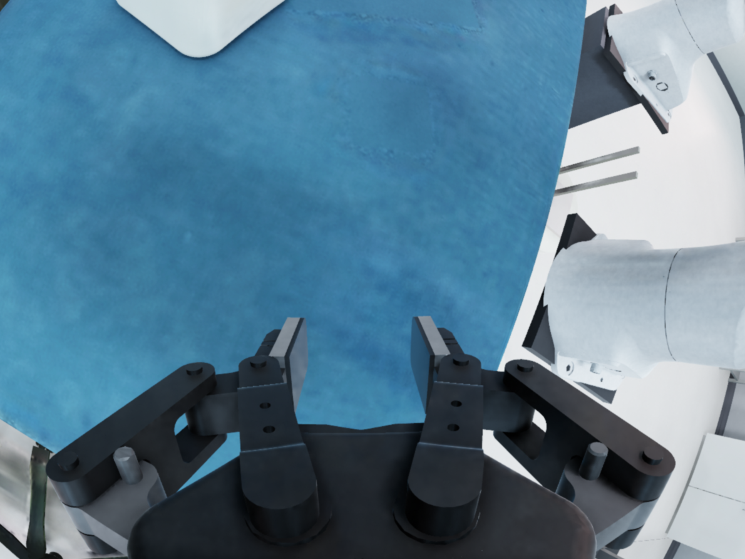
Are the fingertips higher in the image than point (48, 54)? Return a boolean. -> False.
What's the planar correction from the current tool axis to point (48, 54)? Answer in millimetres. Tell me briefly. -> Approximately 262 millimetres left and 186 millimetres up.
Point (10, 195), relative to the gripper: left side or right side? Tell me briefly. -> Going by the photo, left.
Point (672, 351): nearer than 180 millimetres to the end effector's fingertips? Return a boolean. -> false
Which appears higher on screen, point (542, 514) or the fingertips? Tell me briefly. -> In the image, the fingertips appear higher than point (542, 514).
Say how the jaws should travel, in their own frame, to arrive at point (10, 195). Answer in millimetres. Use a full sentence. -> It's 270 millimetres left, 67 millimetres up and 90 millimetres forward in the gripper's frame.
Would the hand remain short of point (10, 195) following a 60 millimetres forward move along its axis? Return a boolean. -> true
